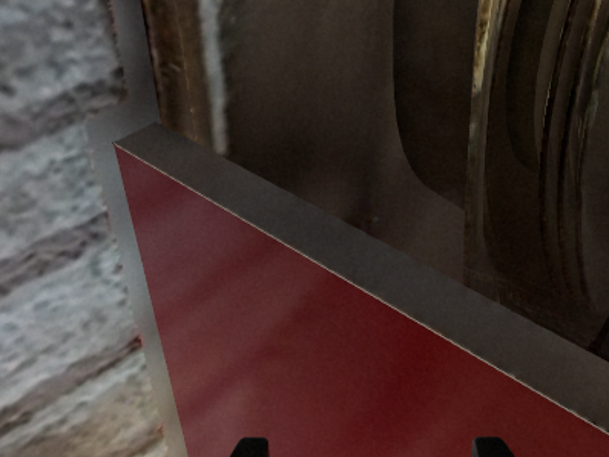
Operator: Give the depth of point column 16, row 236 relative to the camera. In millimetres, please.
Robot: That's 326 mm.
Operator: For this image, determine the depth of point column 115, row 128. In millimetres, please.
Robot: 338 mm or so.
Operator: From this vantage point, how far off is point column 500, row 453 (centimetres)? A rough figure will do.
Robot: I'd estimate 12 cm.
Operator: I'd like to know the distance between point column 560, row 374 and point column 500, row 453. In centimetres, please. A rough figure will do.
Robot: About 7 cm, straight-line.
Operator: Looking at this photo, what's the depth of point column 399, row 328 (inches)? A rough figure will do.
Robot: Somewhere near 8 in.
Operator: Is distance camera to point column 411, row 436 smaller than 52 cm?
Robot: yes
